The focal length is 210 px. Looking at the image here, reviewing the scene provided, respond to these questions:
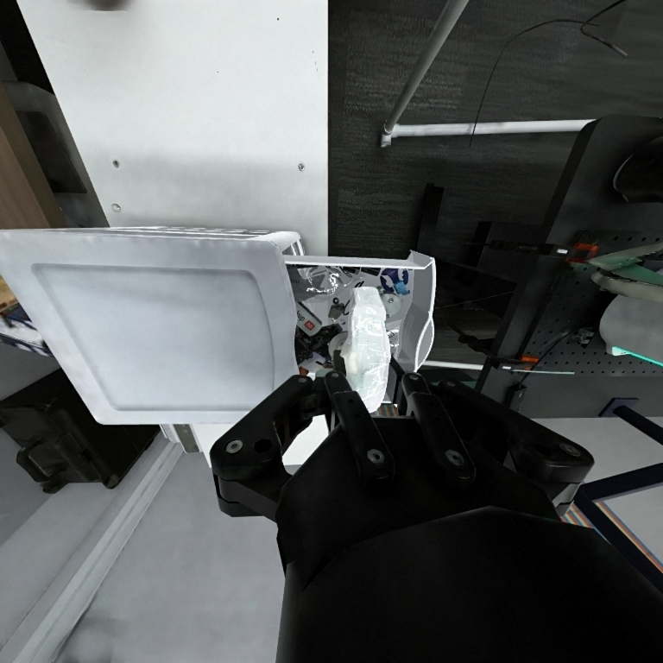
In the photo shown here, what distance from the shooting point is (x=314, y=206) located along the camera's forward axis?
28.8 centimetres

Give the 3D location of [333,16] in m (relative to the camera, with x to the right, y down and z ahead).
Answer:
(0.007, -1.066, 0.724)

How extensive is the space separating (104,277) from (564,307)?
0.67 metres

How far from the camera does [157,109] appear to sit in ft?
0.79

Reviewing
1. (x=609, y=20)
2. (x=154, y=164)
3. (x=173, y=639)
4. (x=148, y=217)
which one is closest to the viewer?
(x=154, y=164)

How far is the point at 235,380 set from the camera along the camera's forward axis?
201 millimetres

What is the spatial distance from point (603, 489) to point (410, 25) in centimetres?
146.1

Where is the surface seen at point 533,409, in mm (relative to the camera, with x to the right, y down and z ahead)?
(528, 204, 558)

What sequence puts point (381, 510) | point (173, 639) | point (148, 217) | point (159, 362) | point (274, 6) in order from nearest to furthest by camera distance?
1. point (381, 510)
2. point (159, 362)
3. point (274, 6)
4. point (148, 217)
5. point (173, 639)

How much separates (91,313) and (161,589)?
1189 mm

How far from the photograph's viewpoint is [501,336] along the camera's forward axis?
18.26 inches

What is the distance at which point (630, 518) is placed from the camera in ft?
3.04

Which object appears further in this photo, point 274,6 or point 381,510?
point 274,6

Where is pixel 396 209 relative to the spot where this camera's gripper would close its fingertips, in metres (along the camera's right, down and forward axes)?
(0.278, -0.588, 0.818)

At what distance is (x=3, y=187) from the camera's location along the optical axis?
326 mm

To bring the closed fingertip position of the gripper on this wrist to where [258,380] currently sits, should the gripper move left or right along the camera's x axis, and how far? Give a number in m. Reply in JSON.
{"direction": "left", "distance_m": 0.092}

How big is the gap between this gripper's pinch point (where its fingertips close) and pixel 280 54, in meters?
0.33

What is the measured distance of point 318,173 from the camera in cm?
27.2

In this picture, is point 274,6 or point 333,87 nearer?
point 274,6

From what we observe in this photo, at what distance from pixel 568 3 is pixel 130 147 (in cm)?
146.1

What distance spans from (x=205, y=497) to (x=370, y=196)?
1608 mm

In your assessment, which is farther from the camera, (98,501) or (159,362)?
(98,501)

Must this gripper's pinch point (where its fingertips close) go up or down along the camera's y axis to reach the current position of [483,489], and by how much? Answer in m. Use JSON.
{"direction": "down", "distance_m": 0.024}

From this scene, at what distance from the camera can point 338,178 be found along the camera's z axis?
3.039ft

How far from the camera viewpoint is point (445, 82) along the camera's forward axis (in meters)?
0.81

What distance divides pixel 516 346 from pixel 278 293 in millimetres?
543

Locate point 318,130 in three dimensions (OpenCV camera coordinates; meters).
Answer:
(-0.016, -0.238, 0.253)
